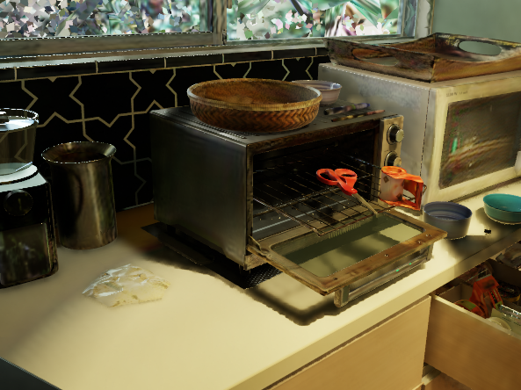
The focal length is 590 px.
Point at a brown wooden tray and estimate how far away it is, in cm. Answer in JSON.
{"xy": [437, 63], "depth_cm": 130.6}
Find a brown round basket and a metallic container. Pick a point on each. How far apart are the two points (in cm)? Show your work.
Brown round basket: at (231, 101), depth ≈ 120.2 cm
Metallic container: at (79, 197), depth ≈ 109.7 cm
Gap across the image ≈ 32.4 cm
Depth gap = 120.2 − 109.7 = 10.5 cm
Total distance = √(gap across the image² + depth gap²) = √(32.4² + 10.5²) = 34.1 cm
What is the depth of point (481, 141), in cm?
144.0
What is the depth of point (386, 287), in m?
1.060
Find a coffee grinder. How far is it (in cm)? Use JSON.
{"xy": [18, 245], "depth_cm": 97.6}
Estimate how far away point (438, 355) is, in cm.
118.8
